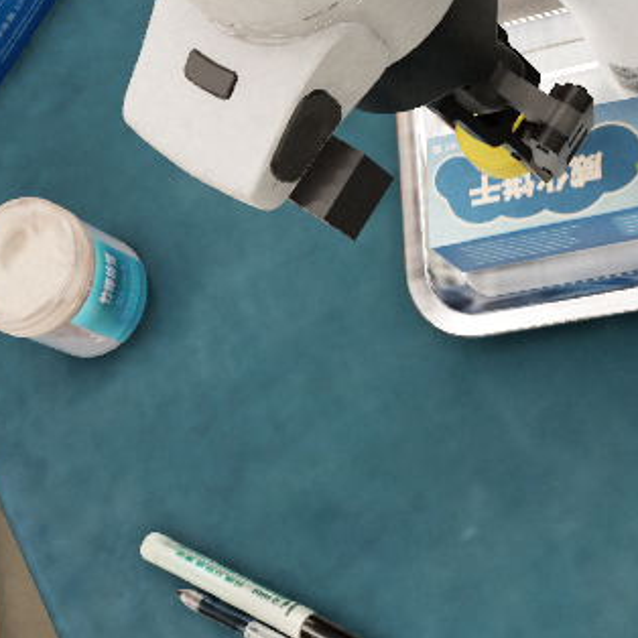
Depth of pixel <72, 360> from the viewer? Reply in plain English. It's roughly 0.849m from the lens.
How far does the camera sit from the clear jar located at <104, 305>? Reply in plain English. Close to 0.802m.
How far from the camera would you say pixel <472, 86> is? Reply in plain English. Roughly 0.538m from the viewpoint.
Is pixel <525, 228> less than 1m from the camera? Yes or no? Yes.
For this image, determine the depth of pixel <15, 513>. Reply in plain English. 0.841m.
I'm checking: pixel <116, 273> further than 1.9m from the camera? Yes or no? No.
What is the depth value of pixel <324, 98>? Reply in plain English. About 0.475m from the camera.
